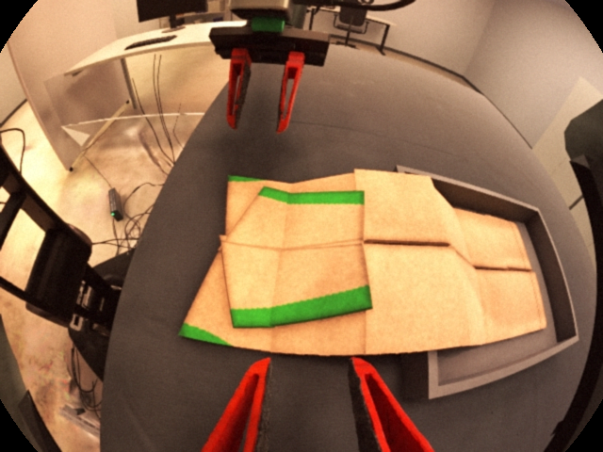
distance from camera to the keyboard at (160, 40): 97.2 cm
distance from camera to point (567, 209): 35.4 cm
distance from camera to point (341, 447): 11.9 cm
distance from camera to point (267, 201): 21.5 cm
